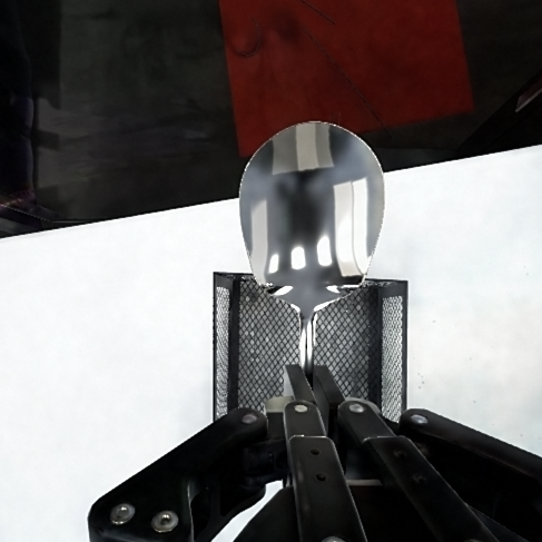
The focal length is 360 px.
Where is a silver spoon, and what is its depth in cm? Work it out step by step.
Pixel: (325, 166)
Endpoints: (241, 230), (367, 272)
Size in the image = sqrt((367 - 241)**2 + (272 - 230)**2) = 133 px
Actual size ~ 5.9 cm
Distance = focal length * actual size / size in the image = 360 * 5.9 / 133 = 16.0 cm
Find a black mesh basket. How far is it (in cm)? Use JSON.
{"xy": [219, 282], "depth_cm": 21.2}
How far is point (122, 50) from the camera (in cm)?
107.4
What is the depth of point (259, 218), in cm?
16.6
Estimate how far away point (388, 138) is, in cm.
94.5
